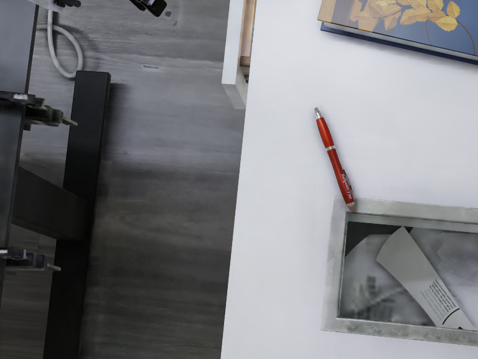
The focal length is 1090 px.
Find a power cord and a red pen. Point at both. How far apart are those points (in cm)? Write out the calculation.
Power cord: pixel (50, 34), depth ~ 231.0 cm
Red pen: pixel (327, 133), depth ~ 134.4 cm
Gap in the image plane ~ 56.5 cm
Depth gap = 231.0 - 134.4 = 96.6 cm
Distance = sqrt(gap in the image plane**2 + depth gap**2) = sqrt(56.5**2 + 96.6**2) = 111.9 cm
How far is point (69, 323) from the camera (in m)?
2.166
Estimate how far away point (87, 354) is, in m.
2.223
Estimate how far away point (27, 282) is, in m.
2.258
